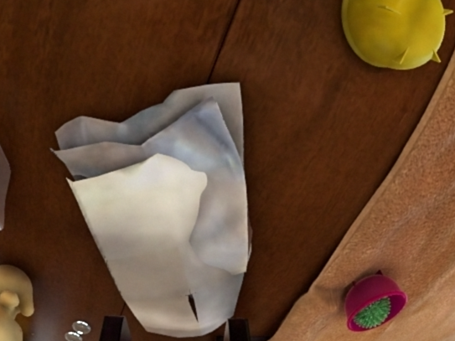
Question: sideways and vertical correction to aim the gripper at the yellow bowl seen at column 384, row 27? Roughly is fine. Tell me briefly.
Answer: 10 centimeters to the right and 11 centimeters up, roughly.

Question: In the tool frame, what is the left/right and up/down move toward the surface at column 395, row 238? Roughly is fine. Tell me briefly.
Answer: Shift 18 centimeters to the right and 5 centimeters down.

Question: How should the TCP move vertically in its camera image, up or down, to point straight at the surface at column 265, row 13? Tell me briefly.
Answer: Up in the wrist-cam view.

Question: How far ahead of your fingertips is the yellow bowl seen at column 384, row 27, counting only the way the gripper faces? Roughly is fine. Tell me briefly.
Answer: 7 centimeters or so.

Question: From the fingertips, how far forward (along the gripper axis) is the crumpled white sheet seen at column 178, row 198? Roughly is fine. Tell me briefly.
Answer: Roughly 8 centimeters ahead of the tips.

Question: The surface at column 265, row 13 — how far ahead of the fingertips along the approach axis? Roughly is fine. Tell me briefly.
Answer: Around 10 centimeters to go.

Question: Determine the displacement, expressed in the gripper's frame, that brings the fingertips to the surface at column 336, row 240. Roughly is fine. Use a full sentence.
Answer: You'd move 12 centimeters to the right, 5 centimeters down and 10 centimeters forward.

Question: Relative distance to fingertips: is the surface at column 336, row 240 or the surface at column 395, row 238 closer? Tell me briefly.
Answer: Pretty sure it's the surface at column 336, row 240.

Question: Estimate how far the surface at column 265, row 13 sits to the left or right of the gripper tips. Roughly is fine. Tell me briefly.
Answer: 4 centimeters to the right.

